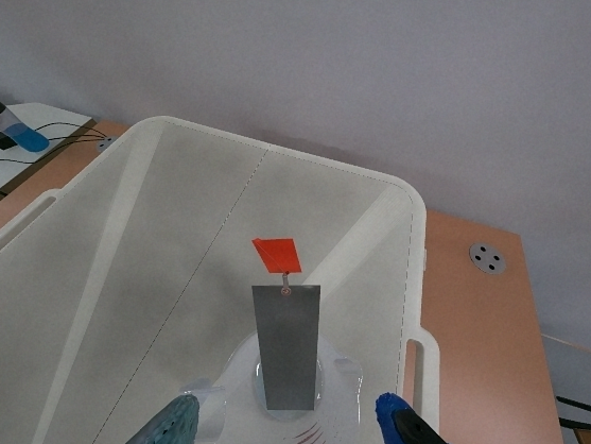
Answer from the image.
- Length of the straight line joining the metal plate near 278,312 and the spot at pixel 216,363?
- 13.3cm
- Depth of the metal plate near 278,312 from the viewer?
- 13.7cm
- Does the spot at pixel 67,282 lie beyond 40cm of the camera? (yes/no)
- no
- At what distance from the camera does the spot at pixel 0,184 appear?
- 55.8cm
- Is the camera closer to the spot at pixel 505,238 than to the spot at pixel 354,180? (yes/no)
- no
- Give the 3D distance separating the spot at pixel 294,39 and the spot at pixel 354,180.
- 27.3cm
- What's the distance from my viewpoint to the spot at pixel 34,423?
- 18.5cm
